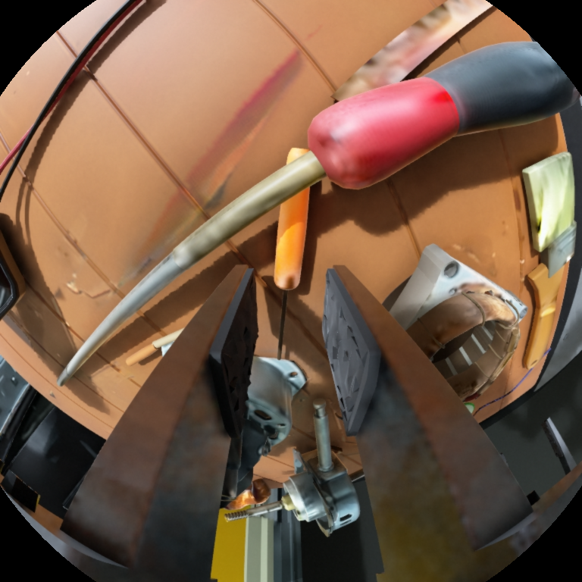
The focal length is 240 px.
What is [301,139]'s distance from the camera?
0.207 feet

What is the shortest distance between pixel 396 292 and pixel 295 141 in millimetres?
65

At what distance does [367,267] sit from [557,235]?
0.110 metres

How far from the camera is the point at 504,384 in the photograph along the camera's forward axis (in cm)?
14.8

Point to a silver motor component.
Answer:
(326, 489)

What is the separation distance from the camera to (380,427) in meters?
0.032

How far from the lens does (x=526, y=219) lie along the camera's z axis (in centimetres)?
7.2

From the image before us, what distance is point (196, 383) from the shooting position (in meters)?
0.029

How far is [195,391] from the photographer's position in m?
0.028

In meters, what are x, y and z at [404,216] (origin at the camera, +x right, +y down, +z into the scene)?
(0.041, -0.027, 0.079)

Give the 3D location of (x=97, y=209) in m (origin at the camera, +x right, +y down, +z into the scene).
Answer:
(-0.075, -0.032, 0.068)

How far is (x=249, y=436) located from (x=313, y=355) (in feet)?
0.160

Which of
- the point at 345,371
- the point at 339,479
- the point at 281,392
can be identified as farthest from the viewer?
the point at 339,479

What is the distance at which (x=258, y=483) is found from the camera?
0.219 m

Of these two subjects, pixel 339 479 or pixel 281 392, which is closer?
pixel 281 392

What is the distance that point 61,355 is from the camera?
112 mm

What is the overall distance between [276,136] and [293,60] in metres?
0.027

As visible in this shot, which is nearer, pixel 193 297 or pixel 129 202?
pixel 129 202
